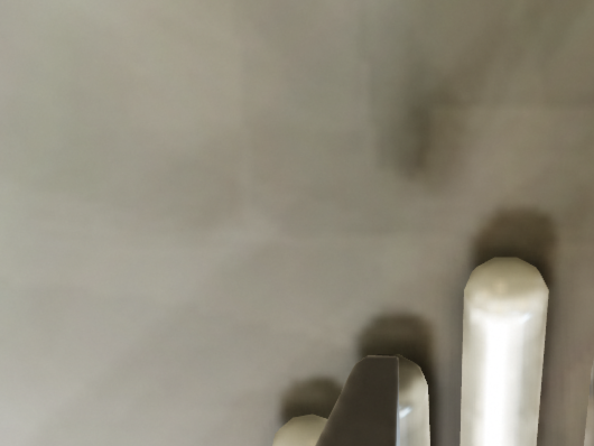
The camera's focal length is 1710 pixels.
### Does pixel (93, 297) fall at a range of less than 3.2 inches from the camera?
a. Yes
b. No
b

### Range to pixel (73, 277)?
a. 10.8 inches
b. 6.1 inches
b

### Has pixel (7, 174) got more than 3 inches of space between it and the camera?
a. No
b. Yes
b

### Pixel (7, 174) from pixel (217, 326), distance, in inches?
1.0 inches

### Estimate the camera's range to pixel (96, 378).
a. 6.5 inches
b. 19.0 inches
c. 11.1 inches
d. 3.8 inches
a

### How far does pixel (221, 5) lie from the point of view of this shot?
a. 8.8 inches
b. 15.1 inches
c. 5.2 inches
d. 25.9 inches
c

